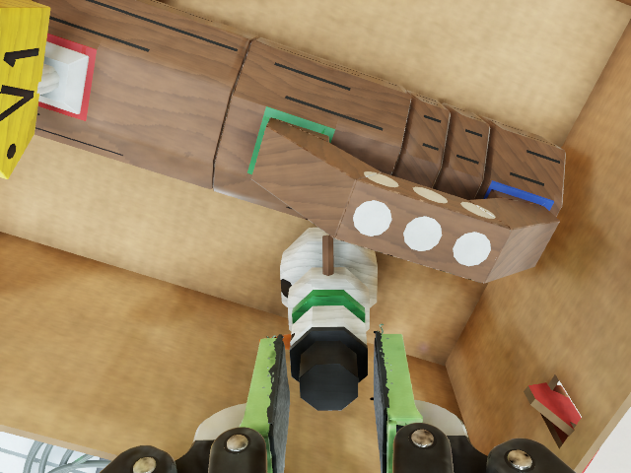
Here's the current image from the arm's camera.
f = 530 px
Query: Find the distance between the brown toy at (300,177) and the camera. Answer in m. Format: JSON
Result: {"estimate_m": 0.135}
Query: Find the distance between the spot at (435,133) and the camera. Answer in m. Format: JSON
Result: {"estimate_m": 0.162}
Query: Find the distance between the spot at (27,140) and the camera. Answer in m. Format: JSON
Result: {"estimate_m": 0.139}
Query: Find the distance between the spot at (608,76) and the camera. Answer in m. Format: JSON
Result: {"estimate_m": 0.189}
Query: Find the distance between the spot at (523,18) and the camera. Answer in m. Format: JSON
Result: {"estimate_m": 0.187}
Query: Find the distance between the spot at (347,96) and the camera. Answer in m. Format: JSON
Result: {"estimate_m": 0.159}
